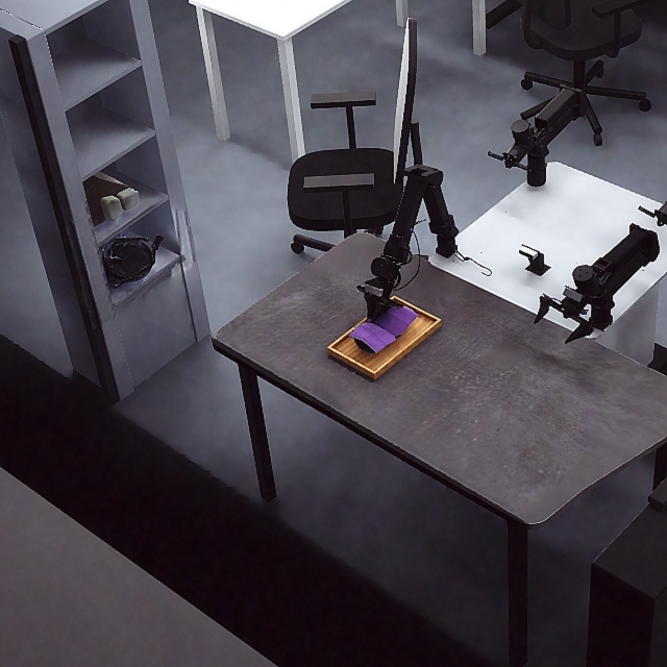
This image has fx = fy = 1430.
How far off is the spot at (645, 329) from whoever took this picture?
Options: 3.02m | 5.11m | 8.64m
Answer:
5.11m
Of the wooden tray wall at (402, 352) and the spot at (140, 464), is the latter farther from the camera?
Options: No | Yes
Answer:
Yes
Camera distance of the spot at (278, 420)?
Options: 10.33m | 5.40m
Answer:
5.40m
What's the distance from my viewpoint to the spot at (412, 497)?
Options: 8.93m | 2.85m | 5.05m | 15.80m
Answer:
5.05m
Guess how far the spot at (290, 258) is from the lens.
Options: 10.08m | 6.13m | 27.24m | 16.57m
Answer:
6.13m
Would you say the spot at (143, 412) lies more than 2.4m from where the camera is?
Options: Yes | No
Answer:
Yes
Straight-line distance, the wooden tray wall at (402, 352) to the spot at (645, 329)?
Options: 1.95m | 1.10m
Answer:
1.10m
